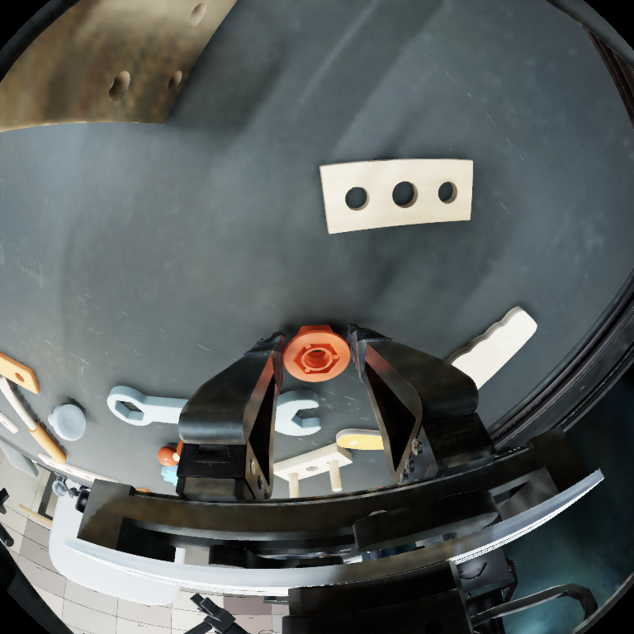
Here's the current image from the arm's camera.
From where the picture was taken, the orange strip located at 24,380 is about 15.2 centimetres away.
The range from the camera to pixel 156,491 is 29.3 centimetres.
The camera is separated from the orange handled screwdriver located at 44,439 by 19.6 centimetres.
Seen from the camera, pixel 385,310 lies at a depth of 15.3 centimetres.
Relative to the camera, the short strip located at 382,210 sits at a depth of 11.5 centimetres.
